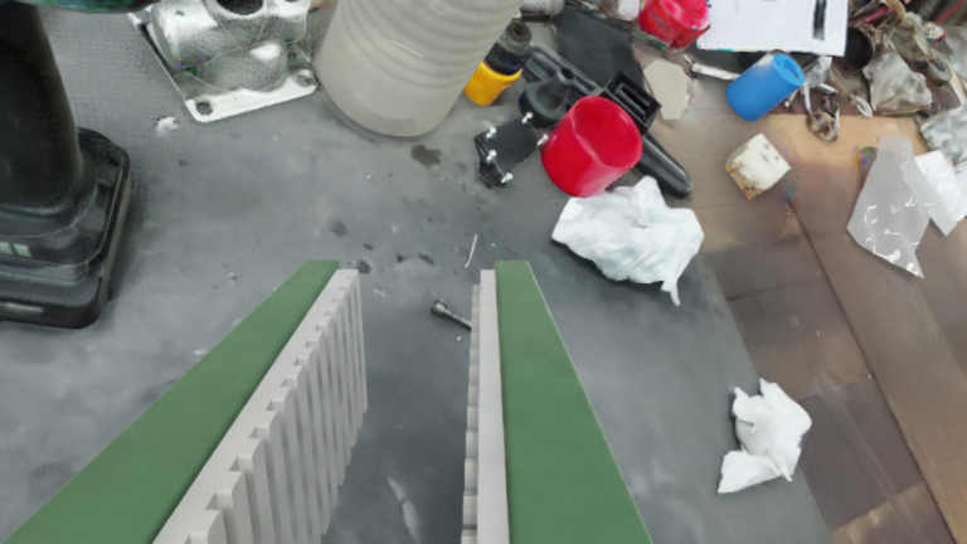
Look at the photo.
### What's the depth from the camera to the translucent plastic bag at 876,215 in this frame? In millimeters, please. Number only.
564

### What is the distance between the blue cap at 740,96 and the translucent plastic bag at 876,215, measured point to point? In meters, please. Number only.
0.162

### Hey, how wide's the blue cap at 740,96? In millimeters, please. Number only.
37

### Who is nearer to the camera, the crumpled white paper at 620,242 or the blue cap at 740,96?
crumpled white paper

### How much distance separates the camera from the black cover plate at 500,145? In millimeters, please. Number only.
400

